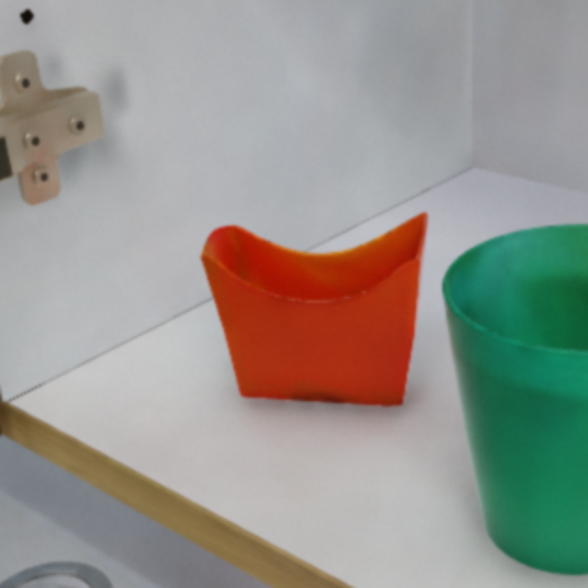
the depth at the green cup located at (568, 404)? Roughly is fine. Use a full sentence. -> Seen from the camera, the green cup located at (568, 404) lies at a depth of 27 cm.
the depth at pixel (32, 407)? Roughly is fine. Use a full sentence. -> Seen from the camera, pixel (32, 407) lies at a depth of 42 cm.
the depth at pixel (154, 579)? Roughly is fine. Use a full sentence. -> Seen from the camera, pixel (154, 579) lies at a depth of 109 cm.
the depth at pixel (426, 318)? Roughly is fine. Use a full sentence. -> Seen from the camera, pixel (426, 318) lies at a depth of 46 cm.
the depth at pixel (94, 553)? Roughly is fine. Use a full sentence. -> Seen from the camera, pixel (94, 553) lies at a depth of 115 cm.
